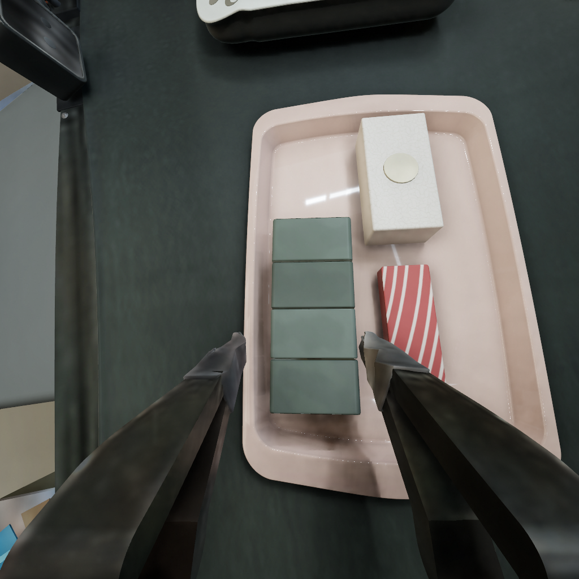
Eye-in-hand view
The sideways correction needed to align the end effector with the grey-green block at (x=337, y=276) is 1.6 centimeters to the right.
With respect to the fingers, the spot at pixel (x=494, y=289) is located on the right.
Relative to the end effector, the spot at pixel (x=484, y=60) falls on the right.
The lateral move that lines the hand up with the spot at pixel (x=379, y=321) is 4.5 centimeters to the right.
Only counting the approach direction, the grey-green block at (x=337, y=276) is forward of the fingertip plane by 1.6 centimeters.
